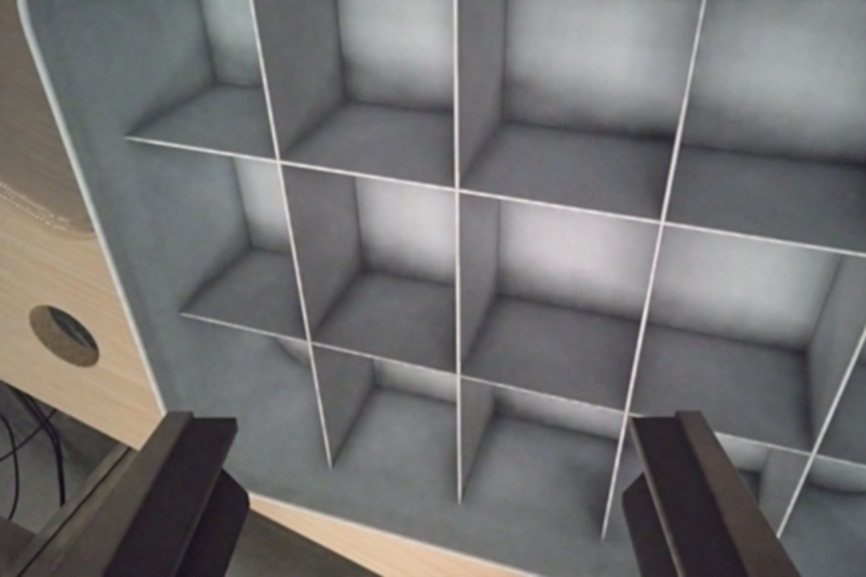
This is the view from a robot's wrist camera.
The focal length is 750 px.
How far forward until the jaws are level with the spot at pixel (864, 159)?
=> 11.7 centimetres
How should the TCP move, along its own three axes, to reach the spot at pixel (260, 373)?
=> 9.3 centimetres to the left, 11.4 centimetres down and 19.5 centimetres forward
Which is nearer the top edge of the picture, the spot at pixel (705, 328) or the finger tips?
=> the spot at pixel (705, 328)
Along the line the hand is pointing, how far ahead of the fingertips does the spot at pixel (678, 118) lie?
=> 13.4 centimetres
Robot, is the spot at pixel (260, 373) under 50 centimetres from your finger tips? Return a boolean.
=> true
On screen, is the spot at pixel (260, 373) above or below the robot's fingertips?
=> above
